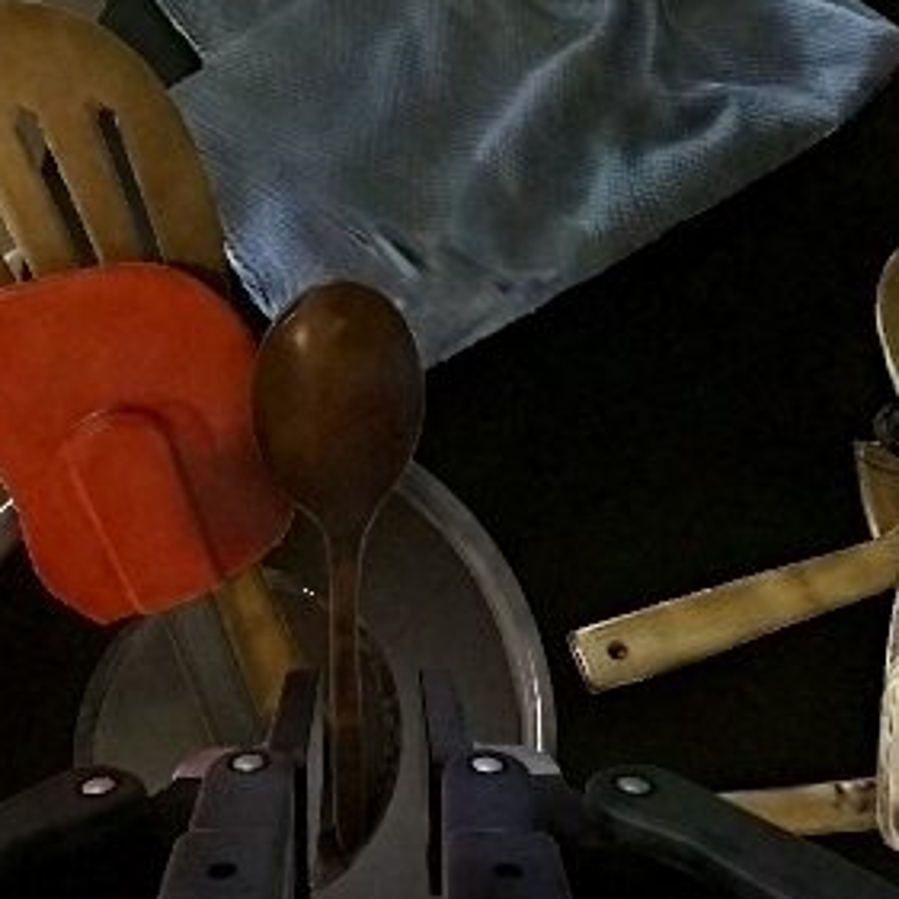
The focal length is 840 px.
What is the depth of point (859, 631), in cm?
38.2
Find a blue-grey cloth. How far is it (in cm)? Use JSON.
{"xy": [487, 11], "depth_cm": 46.9}
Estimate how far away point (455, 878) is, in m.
0.08
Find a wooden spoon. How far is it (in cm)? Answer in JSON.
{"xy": [363, 430], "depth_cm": 18.9}
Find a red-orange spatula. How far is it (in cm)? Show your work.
Location: (87, 449)
Edges: (26, 542), (273, 483)
Size in pixels = √((273 − 26)² + (542 − 483)²) = 254 px
Real size ≈ 5.8 cm
Distance from the camera = focal length × real size / size in pixels = 840 × 5.8 / 254 = 19.2 cm
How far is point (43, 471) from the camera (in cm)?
18.3
